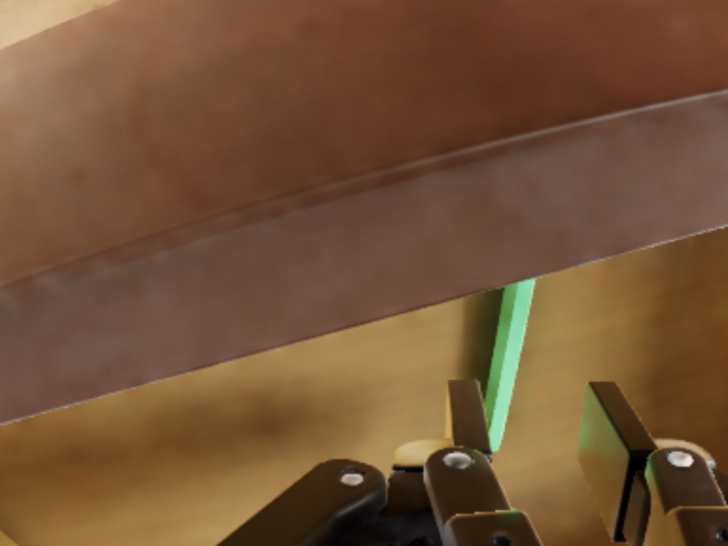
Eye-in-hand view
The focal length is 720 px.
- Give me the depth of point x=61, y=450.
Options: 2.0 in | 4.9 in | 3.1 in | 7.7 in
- 7.7 in
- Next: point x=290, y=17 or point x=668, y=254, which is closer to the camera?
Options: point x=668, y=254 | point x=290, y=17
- point x=290, y=17
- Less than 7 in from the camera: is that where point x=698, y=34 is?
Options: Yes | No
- Yes
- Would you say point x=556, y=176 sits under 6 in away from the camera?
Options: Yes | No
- Yes
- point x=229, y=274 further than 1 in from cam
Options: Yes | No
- Yes
